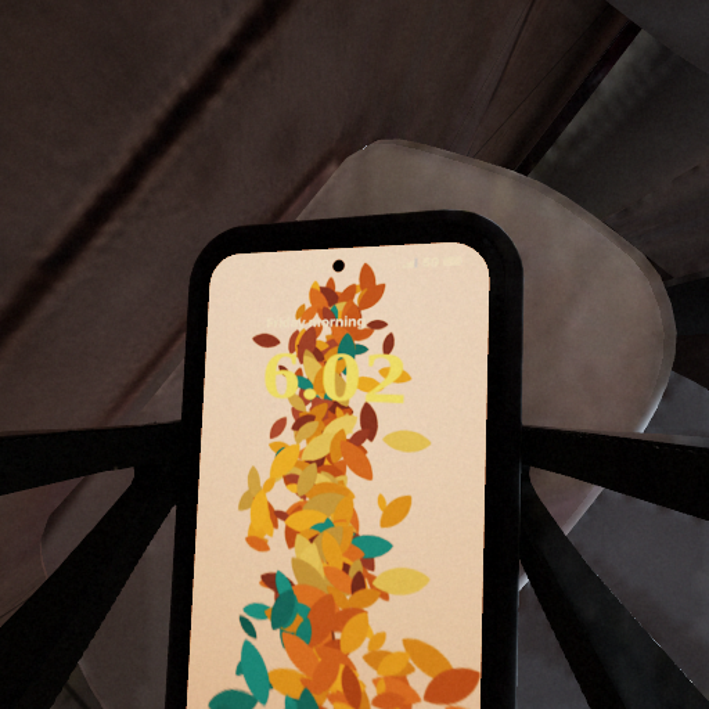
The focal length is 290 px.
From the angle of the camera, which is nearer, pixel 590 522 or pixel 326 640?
pixel 326 640

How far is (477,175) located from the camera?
0.415 feet

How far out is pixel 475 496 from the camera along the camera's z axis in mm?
61

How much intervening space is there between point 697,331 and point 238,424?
0.355 meters

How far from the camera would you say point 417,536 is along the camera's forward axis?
0.208ft

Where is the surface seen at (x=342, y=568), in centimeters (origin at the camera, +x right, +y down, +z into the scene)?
(-0.3, 4.9, 6.7)

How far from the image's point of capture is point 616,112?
0.375 meters

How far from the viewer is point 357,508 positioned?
67mm

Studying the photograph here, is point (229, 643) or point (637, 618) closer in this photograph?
point (229, 643)

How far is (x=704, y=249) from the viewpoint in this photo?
0.751 m

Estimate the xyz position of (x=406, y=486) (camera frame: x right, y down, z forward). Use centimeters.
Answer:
(1.1, 2.9, 6.4)

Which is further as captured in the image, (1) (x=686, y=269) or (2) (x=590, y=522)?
(1) (x=686, y=269)

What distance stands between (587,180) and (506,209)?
511 millimetres

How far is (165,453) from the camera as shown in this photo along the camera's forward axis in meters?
0.070

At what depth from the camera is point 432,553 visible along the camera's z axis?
0.063 metres

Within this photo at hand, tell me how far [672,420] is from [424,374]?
6.14 inches

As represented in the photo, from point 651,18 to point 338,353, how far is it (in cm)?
39.6
